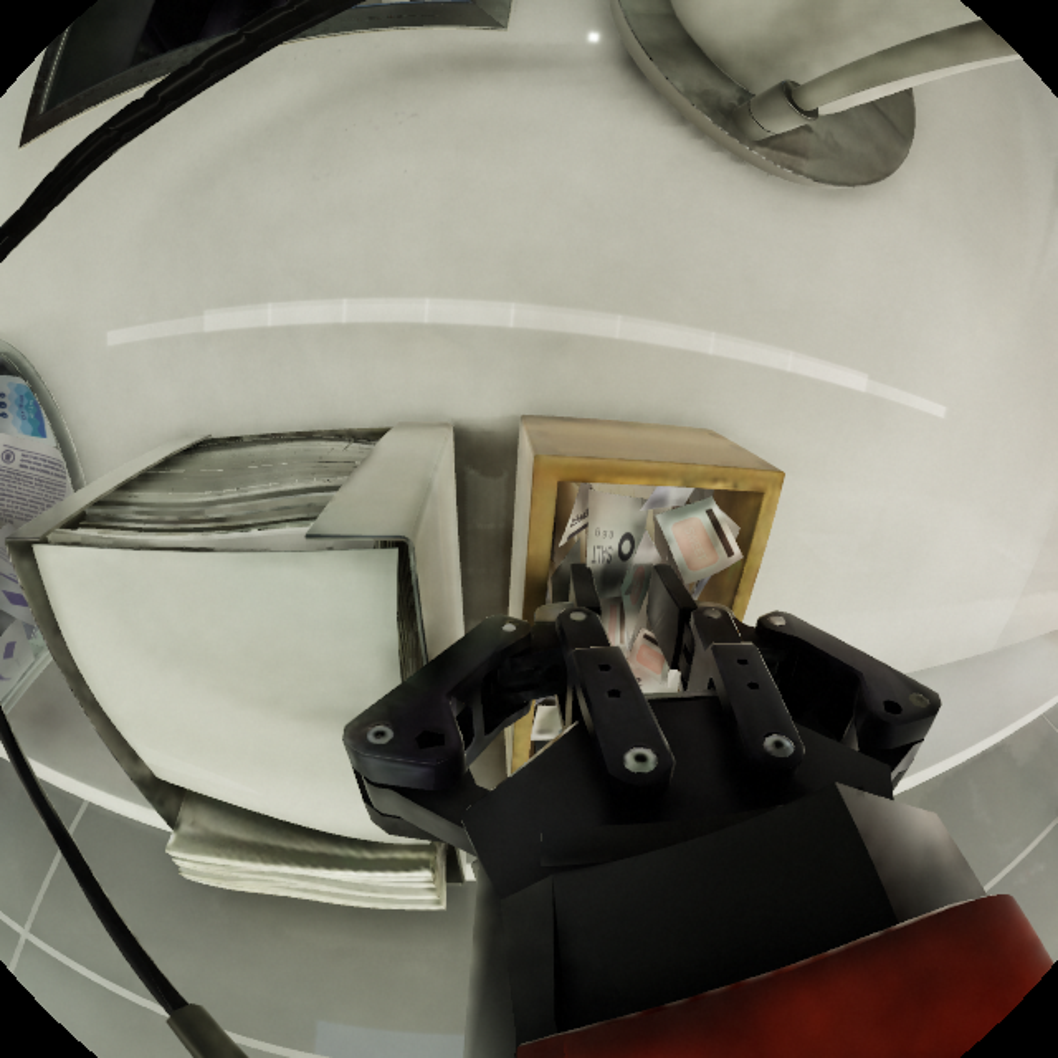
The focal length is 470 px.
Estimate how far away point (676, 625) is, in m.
0.134
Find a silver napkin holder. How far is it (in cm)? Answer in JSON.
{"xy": [395, 485], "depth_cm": 11.5}
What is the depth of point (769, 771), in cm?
6.5
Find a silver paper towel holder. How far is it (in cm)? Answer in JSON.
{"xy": [809, 156], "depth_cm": 13.2}
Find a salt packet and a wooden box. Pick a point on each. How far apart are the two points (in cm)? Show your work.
Salt packet: pixel (605, 538), depth ≈ 15.6 cm
Wooden box: pixel (739, 488), depth ≈ 14.7 cm
Difference across the image ≈ 4.8 cm
Depth difference = 15.6 − 14.7 = 0.9 cm
Straight-line distance = √(difference across the image² + depth difference²) = √(4.8² + 0.9²) = 4.9 cm
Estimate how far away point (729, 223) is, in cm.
16.2
